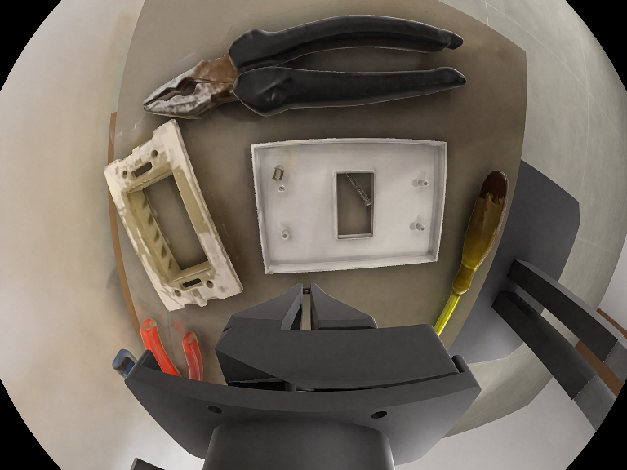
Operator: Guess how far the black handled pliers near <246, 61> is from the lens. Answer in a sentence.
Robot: That's 4.1 in.
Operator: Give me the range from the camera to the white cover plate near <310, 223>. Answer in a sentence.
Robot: The camera is 6.0 in from the white cover plate near <310, 223>.
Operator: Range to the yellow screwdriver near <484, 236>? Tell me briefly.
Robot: Close to 5.4 in.
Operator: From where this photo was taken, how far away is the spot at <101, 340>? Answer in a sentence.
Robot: That's 6.0 in.
